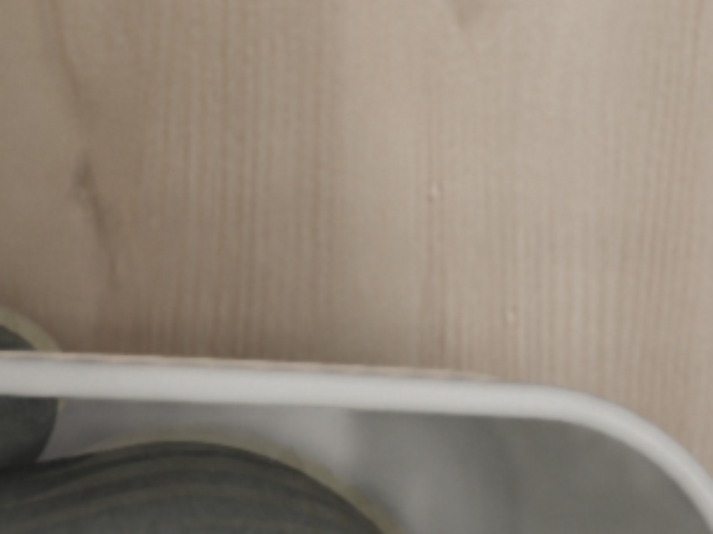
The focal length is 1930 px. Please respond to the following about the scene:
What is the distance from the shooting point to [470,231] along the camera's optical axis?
32.2cm

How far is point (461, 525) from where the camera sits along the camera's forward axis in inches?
12.64

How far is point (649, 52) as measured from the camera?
325 millimetres

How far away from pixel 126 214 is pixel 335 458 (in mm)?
52

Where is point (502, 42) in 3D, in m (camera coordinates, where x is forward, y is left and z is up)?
(0.320, -0.024, 0.037)

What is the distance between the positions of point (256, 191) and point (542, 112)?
50mm

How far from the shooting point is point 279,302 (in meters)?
0.316

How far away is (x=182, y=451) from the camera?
0.965 ft

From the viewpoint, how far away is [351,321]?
0.319 meters

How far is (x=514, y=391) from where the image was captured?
0.229 m

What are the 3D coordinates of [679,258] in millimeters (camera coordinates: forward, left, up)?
(329, -55, 1)

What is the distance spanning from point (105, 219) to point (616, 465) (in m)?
0.095

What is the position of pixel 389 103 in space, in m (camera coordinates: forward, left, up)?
(0.317, -0.005, 0.027)

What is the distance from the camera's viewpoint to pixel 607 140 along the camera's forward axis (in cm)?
32.5

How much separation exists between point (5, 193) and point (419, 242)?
0.223ft

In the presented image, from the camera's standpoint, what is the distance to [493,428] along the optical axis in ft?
1.023
